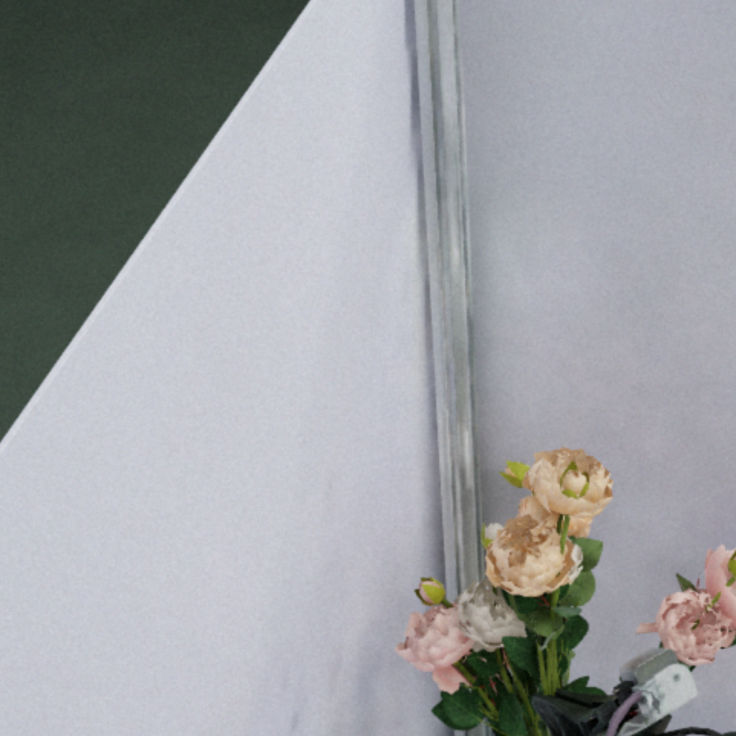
d(the pink flowers @ (458, 669), the pink peony spray @ (683, 620)) (m) ... 0.20
the pink flowers @ (458, 669) observed depth (m) ... 2.27
depth to the pink peony spray @ (683, 620) (m) ... 2.21
depth of the spot at (178, 472) (m) ... 1.80
dist the peach peony spray @ (522, 543) to the spot at (527, 599) (m) ... 0.05
depth reading for the peach peony spray @ (522, 543) (m) ... 2.10
3D dist the spot at (658, 355) to the spot at (113, 727) (m) ... 0.73
the spot at (527, 599) camera depth (m) ... 2.13
